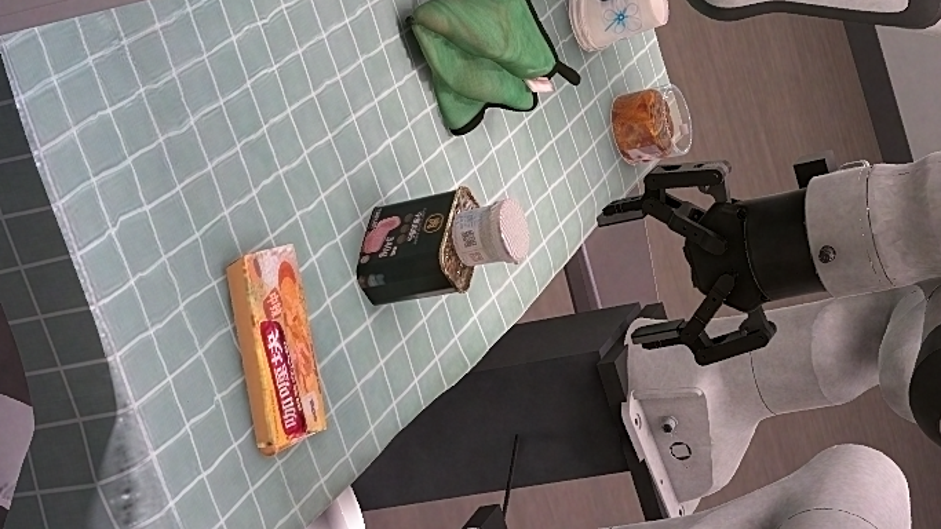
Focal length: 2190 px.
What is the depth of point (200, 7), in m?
1.730
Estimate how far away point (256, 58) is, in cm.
179.5
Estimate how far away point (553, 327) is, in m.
2.445
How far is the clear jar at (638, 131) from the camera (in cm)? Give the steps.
True span ≈ 8.1 cm
Edges: (631, 92), (645, 162)
Span in pixels = √((645 − 631)² + (162 − 92)²) = 71 px
Depth = focal length × true span / span in pixels = 2190 × 8.1 / 71 = 249.8 cm
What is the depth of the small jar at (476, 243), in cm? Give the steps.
True span ≈ 4.7 cm
Edges: (470, 209), (480, 264)
Span in pixels = √((480 − 470)² + (264 − 209)²) = 56 px
Depth = focal length × true span / span in pixels = 2190 × 4.7 / 56 = 183.8 cm
